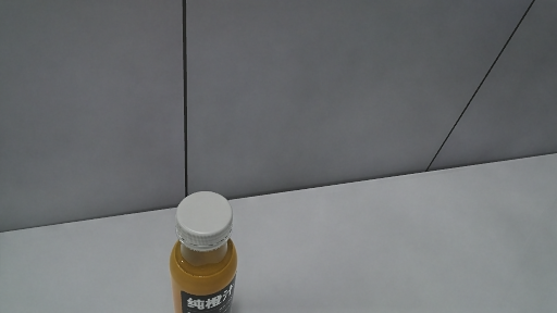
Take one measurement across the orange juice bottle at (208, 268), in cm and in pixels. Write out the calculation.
Real span ≈ 5.0 cm
Edge pixels: (169, 268), (236, 268)
Span in the image = 236 - 169 = 67 px
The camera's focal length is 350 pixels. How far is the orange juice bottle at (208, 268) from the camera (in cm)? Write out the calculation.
Depth = focal length * real span / span in the image = 350 * 5.0 / 67 = 26.1 cm
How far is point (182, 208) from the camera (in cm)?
23.7
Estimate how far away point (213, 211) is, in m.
0.239
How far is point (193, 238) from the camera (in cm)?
22.8
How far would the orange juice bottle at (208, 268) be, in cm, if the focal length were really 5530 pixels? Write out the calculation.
Depth = focal length * real span / span in the image = 5530 * 5.0 / 67 = 412.7 cm
